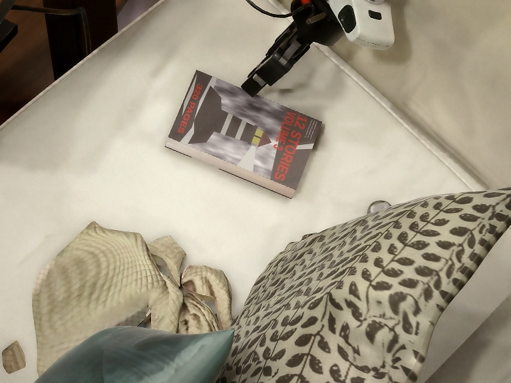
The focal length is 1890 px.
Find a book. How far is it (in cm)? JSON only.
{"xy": [227, 136], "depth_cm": 235.3}
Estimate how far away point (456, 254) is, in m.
1.923
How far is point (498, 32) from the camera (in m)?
2.293
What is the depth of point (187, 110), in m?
2.358
